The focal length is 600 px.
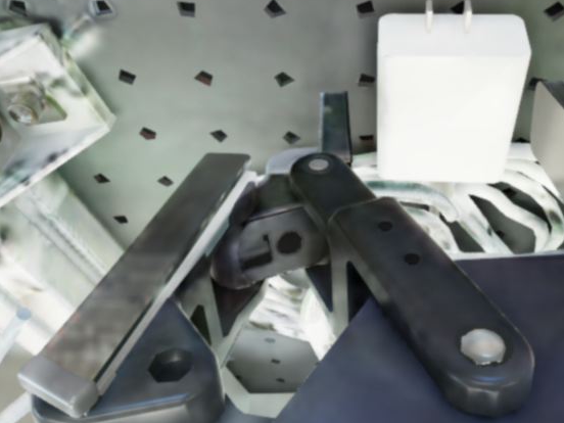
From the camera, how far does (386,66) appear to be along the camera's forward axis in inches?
5.85

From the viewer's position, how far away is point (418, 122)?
0.530ft

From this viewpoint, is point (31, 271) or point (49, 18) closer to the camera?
point (49, 18)

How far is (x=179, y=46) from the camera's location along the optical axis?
17.8 centimetres

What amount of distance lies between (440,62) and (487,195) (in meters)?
0.074

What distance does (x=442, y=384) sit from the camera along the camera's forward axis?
74 millimetres

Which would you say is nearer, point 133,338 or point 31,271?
point 133,338

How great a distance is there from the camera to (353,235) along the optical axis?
9.4 cm

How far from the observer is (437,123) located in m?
0.161

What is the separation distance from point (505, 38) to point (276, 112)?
0.077 m

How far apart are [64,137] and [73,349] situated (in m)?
0.135

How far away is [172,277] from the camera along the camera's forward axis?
9.3 centimetres

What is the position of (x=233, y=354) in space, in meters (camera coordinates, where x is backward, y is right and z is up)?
(-0.342, -0.026, -0.077)

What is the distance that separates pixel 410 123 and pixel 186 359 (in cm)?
10.1

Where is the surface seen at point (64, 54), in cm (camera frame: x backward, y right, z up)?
(-18.1, -6.5, 4.7)

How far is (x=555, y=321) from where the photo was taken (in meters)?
0.083
